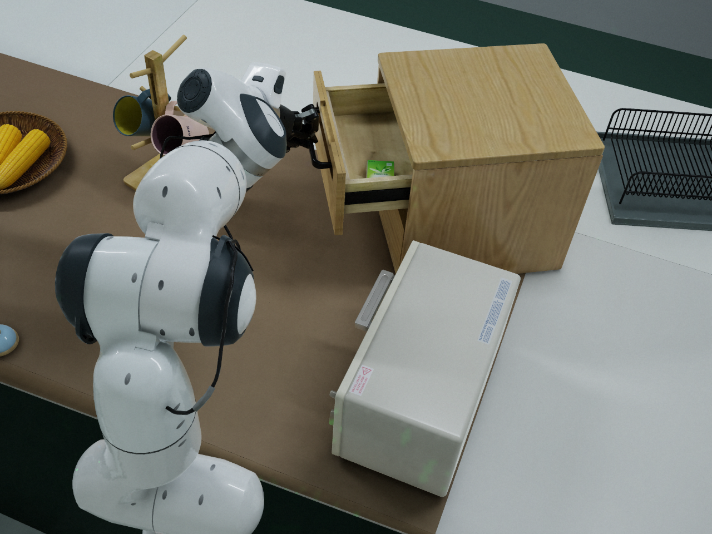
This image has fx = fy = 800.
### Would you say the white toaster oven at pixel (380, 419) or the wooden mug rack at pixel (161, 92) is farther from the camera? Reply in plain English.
The wooden mug rack lies farther out.

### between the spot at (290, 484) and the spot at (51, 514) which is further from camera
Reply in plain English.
The spot at (51, 514) is further.

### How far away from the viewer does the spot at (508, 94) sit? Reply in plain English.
About 152 centimetres.

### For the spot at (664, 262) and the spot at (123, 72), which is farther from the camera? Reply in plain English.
The spot at (123, 72), by depth.

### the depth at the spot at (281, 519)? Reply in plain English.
Close to 206 centimetres.

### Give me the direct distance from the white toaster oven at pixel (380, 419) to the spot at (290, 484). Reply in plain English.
About 23 centimetres apart.

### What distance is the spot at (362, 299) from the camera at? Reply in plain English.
159 centimetres from the camera.

